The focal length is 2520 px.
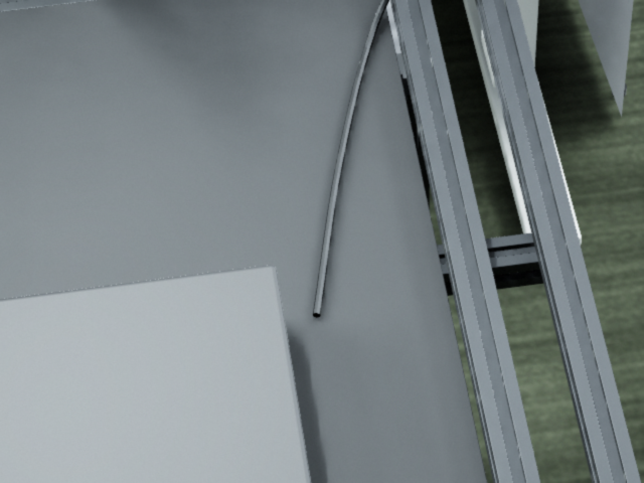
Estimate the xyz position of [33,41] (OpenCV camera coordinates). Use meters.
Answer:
(-0.245, -0.170, 2.145)

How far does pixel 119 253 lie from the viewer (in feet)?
6.573

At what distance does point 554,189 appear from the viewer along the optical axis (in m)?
2.000

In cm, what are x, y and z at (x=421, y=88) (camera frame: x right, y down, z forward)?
(8.1, -12.6, 206.9)

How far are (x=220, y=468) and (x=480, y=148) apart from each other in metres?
1.279

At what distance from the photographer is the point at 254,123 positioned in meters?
2.082

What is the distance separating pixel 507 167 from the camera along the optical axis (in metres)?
2.973

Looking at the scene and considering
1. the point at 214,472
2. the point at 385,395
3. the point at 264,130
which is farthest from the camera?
the point at 264,130

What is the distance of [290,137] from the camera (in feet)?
6.798

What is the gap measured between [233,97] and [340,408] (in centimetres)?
32.5

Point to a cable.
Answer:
(363, 58)

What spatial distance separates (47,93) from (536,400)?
2.889ft

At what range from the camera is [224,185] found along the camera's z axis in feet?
6.702

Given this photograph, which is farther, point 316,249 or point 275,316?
point 316,249

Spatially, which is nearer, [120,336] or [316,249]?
[120,336]

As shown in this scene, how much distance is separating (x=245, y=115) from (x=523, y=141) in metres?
0.234

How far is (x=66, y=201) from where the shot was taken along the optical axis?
6.683 ft

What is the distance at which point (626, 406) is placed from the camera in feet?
9.137
